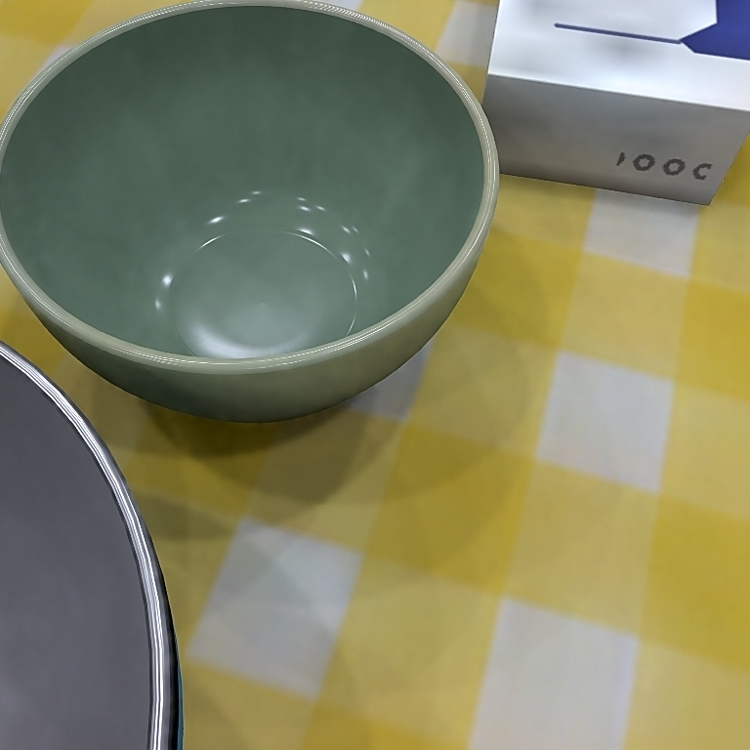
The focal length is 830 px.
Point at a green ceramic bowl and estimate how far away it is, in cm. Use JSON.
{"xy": [250, 213], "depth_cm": 20.3}
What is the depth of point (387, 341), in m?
0.14
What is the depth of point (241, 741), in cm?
14.9
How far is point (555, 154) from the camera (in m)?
0.21
